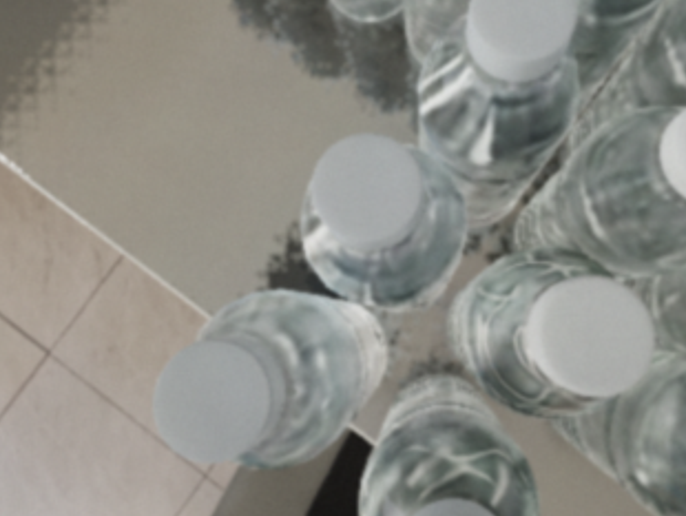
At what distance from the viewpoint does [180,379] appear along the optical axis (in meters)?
0.154

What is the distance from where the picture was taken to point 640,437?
187 mm

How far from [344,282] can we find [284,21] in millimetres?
248

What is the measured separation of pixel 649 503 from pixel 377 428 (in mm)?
183

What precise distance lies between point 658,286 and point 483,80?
0.470 ft

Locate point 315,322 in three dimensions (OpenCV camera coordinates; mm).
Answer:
(-7, 19, 194)

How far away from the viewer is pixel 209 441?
152mm

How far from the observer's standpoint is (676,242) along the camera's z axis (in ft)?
0.578

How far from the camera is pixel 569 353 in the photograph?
0.470ft

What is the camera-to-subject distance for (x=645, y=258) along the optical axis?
18.9 cm

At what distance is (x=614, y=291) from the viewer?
0.469ft

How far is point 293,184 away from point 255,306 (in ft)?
0.626

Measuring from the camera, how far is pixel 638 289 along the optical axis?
0.928 feet

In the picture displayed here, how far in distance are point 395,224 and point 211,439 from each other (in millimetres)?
65

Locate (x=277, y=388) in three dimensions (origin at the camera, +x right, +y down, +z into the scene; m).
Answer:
(-0.015, 0.031, 0.156)

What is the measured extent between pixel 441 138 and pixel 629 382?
0.336 feet

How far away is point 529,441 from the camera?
0.344m

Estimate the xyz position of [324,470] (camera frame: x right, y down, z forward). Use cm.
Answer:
(-2.4, 33.8, 104.9)
